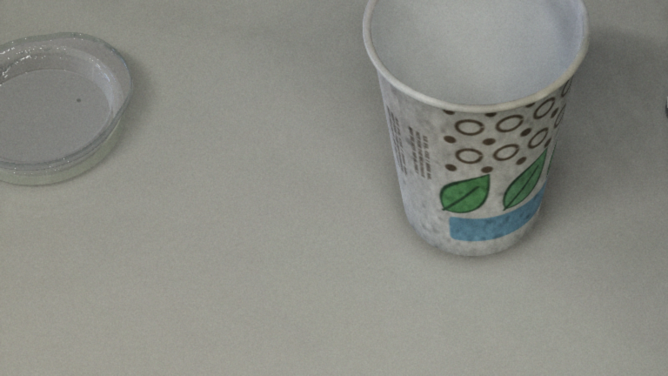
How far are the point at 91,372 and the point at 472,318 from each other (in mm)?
160

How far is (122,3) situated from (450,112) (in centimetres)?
25.0

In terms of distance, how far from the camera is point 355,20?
0.91m

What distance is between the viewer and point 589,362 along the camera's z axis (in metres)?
0.79

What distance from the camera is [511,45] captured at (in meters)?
0.81

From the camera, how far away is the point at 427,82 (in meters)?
0.82

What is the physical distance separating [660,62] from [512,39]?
11.3 centimetres

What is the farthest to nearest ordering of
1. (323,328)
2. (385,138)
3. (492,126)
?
(385,138)
(323,328)
(492,126)

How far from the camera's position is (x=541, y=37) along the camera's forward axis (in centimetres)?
79.1

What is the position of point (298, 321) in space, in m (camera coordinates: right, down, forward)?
(-0.015, 0.056, 0.804)

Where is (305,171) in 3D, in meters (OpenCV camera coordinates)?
(-0.013, -0.008, 0.854)

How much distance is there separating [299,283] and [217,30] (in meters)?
0.15

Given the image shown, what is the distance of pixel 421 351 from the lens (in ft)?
2.60

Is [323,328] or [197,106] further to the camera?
[197,106]

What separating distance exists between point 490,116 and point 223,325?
0.15 metres

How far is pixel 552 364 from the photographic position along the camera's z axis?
2.576 ft

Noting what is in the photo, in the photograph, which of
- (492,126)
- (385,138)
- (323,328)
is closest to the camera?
(492,126)

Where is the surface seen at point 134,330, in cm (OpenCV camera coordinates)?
(-8.4, 6.0, 80.4)

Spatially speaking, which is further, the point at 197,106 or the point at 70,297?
the point at 197,106

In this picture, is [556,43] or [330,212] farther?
[330,212]

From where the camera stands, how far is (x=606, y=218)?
32.70 inches

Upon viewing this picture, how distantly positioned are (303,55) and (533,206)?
0.497ft

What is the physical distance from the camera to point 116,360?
0.80 m
